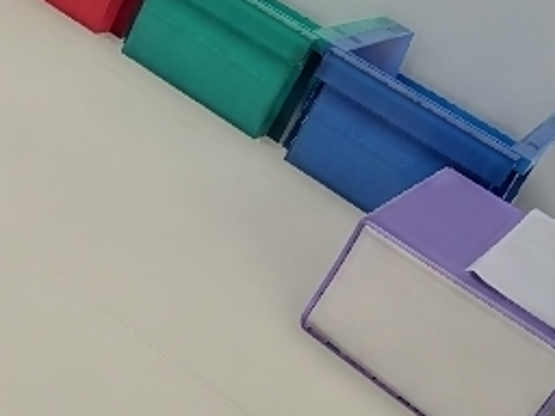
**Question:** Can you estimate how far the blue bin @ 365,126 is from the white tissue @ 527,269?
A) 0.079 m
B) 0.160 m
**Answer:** B)

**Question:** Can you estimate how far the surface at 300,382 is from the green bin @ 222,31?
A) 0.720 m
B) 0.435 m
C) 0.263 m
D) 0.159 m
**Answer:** C)

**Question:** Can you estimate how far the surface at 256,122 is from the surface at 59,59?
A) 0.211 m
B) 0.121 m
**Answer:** B)

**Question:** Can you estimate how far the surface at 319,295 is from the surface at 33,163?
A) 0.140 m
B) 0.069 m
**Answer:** A)

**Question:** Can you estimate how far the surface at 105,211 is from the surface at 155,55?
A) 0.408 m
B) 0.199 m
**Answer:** B)

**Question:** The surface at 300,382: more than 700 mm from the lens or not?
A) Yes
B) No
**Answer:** B)

